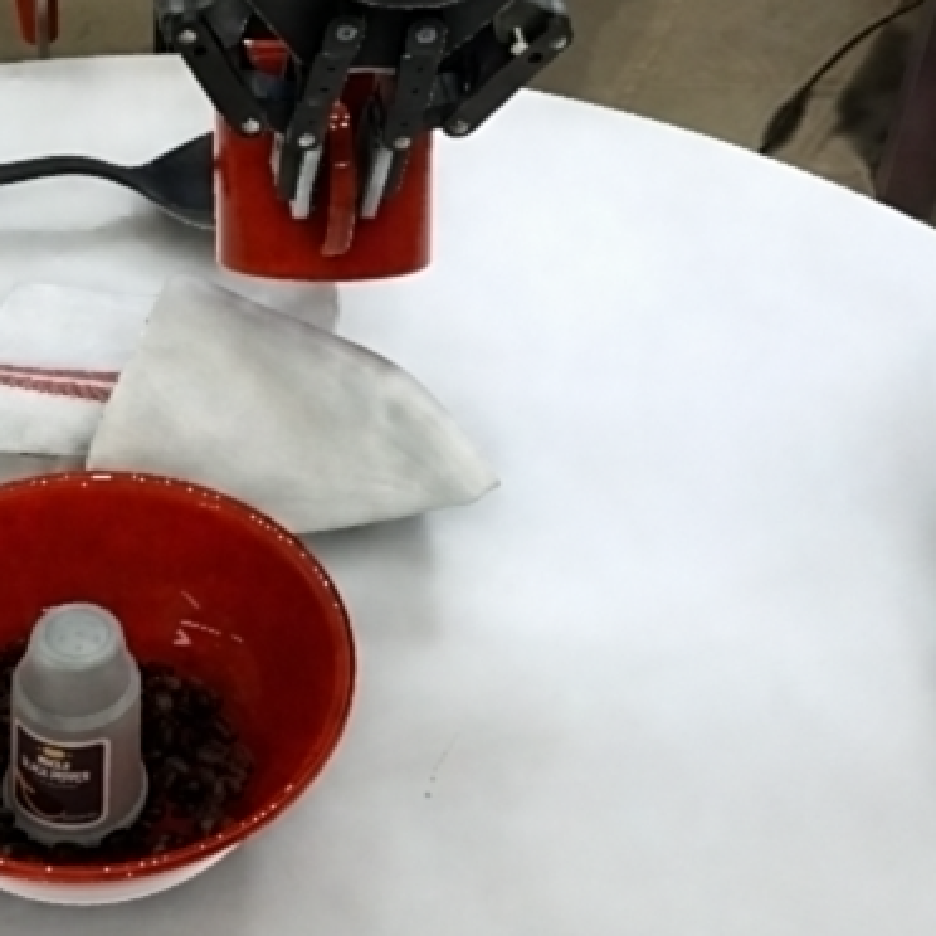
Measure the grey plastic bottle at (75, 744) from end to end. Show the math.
Real size ≈ 7.5 cm
Endpoints: (75, 604), (75, 842)
Size in the image = 842 − 604 = 238 px
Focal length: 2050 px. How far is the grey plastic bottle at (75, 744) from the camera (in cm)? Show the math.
Depth = focal length × real size / size in the image = 2050 × 7.5 / 238 = 64.6 cm
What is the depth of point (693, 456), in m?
0.807
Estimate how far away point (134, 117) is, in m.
0.973
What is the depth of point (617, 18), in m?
2.525
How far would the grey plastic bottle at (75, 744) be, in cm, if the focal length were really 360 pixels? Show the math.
Depth = focal length × real size / size in the image = 360 × 7.5 / 238 = 11.3 cm
